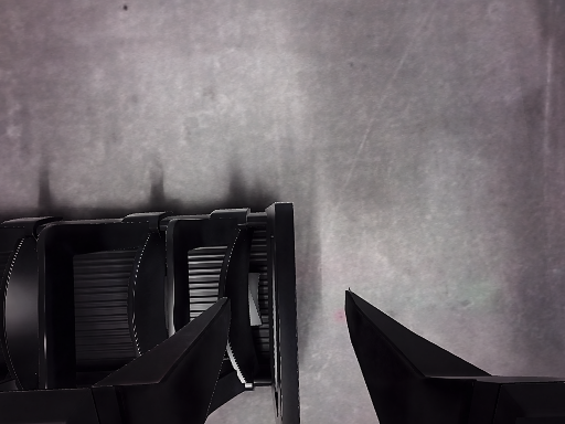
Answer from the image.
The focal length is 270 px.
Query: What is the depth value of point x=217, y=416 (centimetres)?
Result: 19.1
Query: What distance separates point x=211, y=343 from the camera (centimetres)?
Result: 9.3
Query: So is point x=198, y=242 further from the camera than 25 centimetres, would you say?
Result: no
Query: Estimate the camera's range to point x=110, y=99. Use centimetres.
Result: 19.8
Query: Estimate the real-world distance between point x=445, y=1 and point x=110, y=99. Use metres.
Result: 0.254
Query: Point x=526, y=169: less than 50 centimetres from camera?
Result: yes
